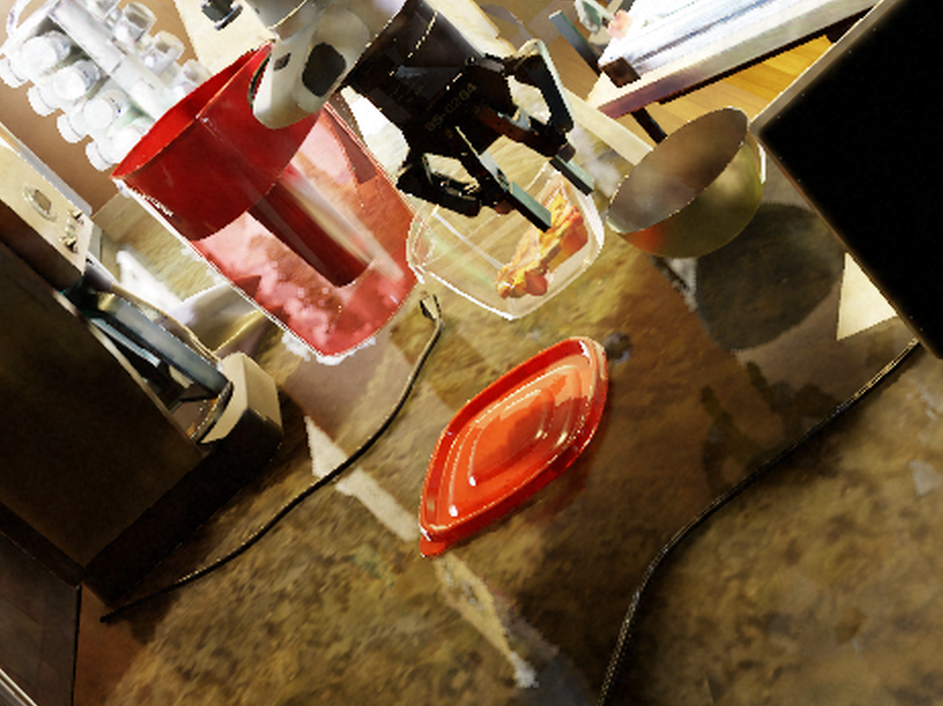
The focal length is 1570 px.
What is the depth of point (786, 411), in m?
0.887
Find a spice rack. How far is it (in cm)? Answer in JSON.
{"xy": [80, 62], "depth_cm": 225.2}
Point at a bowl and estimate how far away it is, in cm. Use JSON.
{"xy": [709, 164], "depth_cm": 113.1}
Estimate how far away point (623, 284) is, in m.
1.149
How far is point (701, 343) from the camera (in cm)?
100.8
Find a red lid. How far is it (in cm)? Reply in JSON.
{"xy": [470, 480], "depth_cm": 106.6}
